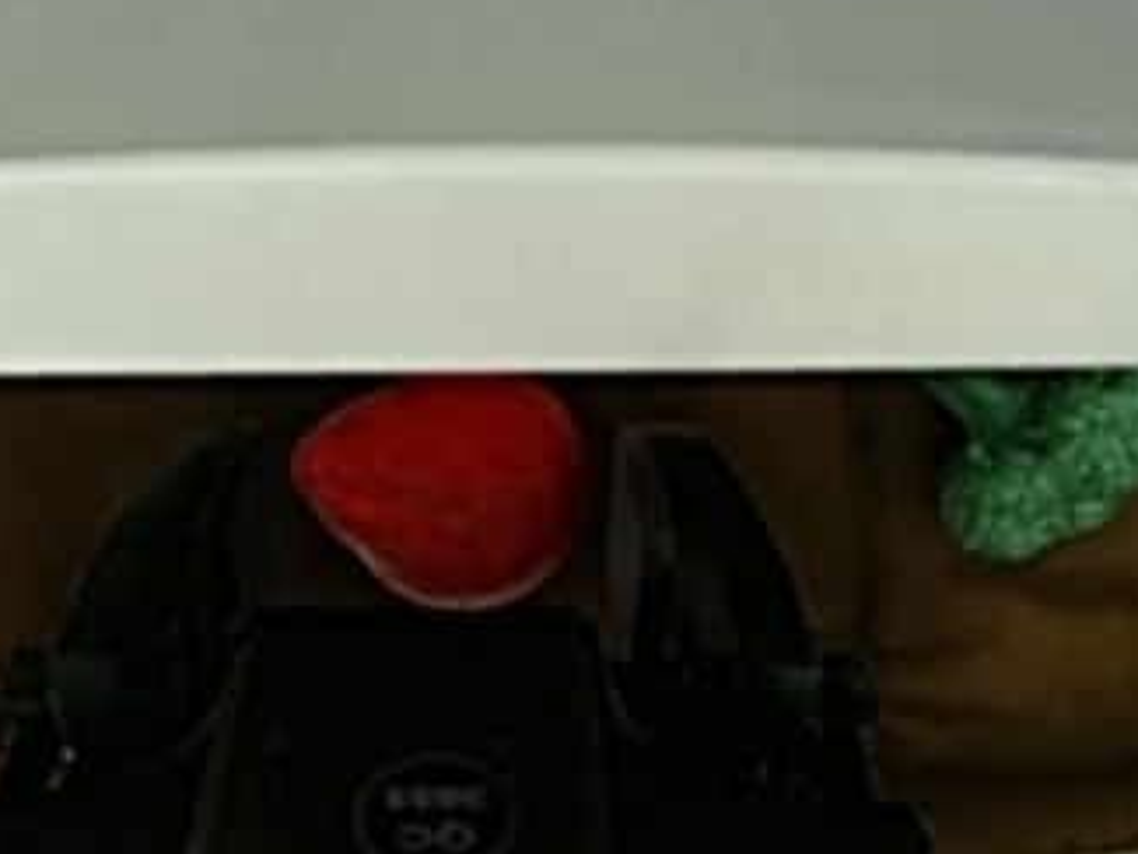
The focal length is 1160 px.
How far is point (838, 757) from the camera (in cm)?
11.6
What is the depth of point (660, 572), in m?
0.133
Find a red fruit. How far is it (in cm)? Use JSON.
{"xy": [467, 512], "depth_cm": 14.4}
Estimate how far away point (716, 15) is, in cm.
6.6
